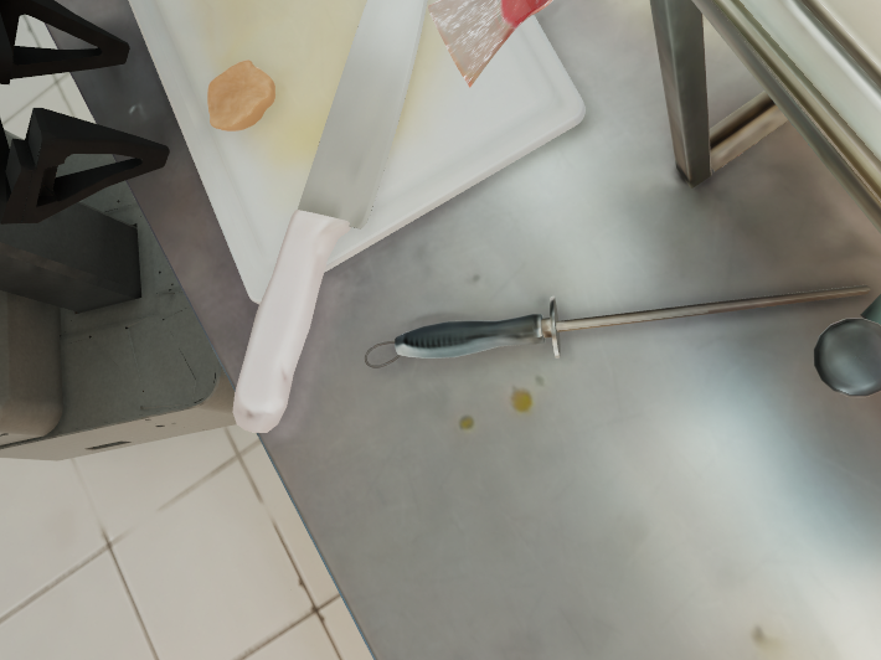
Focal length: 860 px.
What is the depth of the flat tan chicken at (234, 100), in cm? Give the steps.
Real size ≈ 4.9 cm
Edges: (209, 120), (268, 75)
Size in pixels = √((268 - 209)² + (120 - 75)²) = 74 px
Depth = focal length × real size / size in pixels = 860 × 4.9 / 74 = 56.9 cm
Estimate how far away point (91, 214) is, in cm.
124.9
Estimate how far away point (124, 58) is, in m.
0.52
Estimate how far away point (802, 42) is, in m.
0.25
